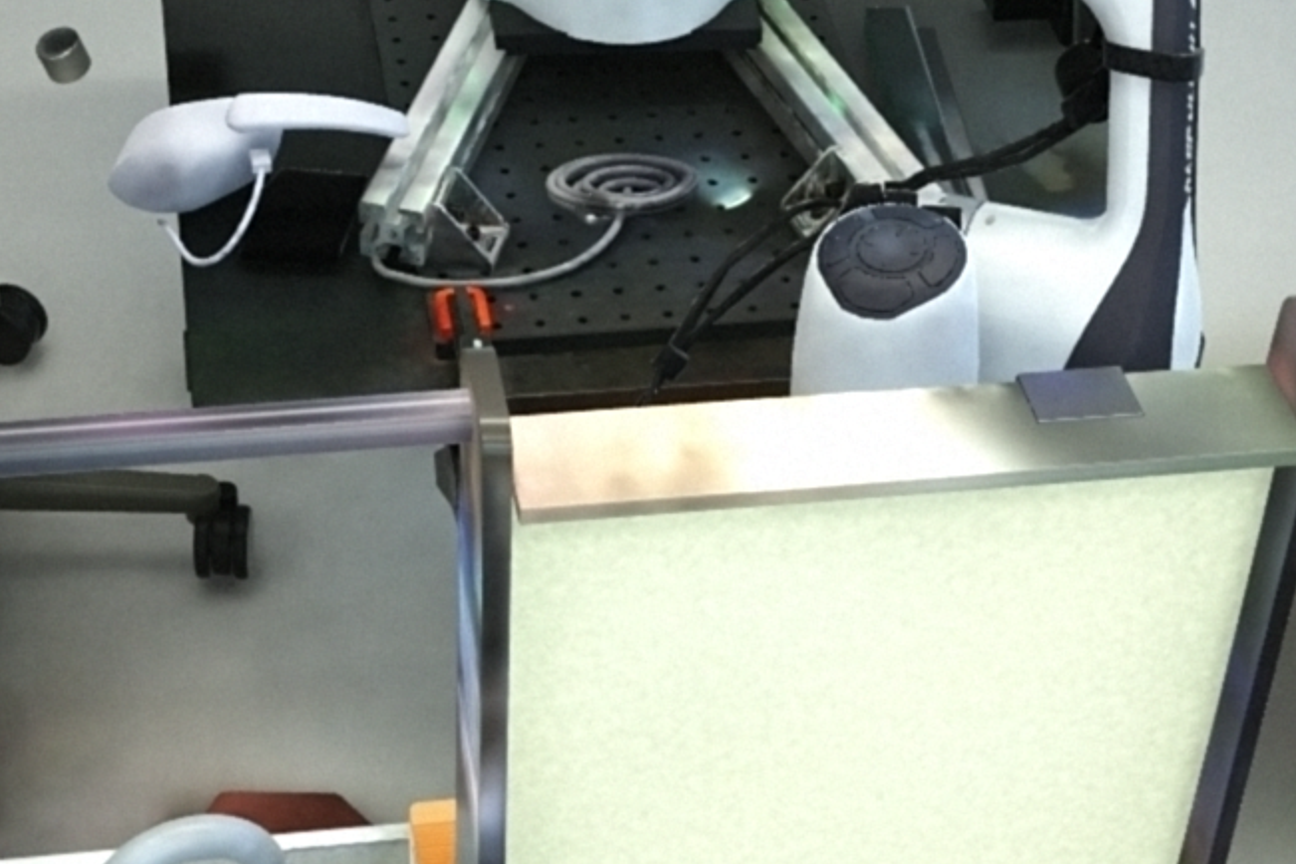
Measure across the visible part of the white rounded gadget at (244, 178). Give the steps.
Real size ≈ 15.7 cm
Edges: (107, 181), (368, 177)
Apparent size = √((368 - 107)² + (181 - 177)²) = 261 px
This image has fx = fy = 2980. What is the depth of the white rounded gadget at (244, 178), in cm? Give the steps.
Distance = focal length × real size / apparent size = 2980 × 15.7 / 261 = 179.3 cm
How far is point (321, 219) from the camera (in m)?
1.788
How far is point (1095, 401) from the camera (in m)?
1.207
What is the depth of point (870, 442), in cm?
118.0
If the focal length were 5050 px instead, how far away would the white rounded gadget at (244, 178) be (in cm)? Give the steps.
Distance = focal length × real size / apparent size = 5050 × 15.7 / 261 = 303.8 cm
